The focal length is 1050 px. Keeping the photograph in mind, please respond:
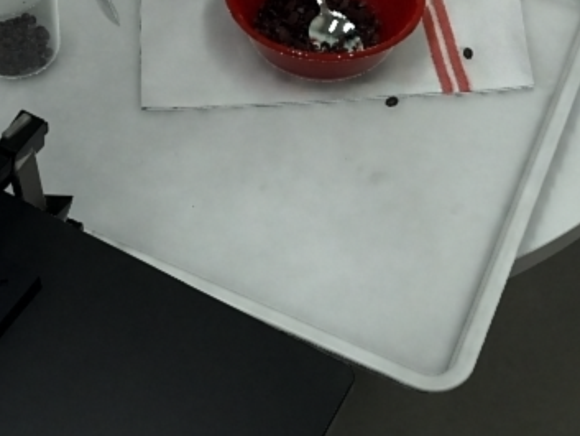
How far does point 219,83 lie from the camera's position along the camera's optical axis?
852 mm

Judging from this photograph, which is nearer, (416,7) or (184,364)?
(184,364)

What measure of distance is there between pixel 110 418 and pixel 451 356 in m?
0.287

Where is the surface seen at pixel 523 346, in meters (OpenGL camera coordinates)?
(0.342, -0.186, -1.571)

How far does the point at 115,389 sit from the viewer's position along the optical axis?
1.685 feet

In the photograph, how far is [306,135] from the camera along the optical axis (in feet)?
2.720

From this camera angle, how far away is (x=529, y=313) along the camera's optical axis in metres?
1.604

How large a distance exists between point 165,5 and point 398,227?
0.292 m

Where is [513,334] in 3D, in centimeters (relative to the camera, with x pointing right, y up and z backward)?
(33.0, -17.1, -158.1)

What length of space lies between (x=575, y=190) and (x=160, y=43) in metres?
0.357

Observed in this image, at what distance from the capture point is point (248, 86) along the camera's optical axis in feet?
2.793

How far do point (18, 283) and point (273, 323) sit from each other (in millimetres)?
213

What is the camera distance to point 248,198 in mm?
790

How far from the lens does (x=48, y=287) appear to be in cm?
54.4

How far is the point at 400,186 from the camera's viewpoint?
0.804 metres
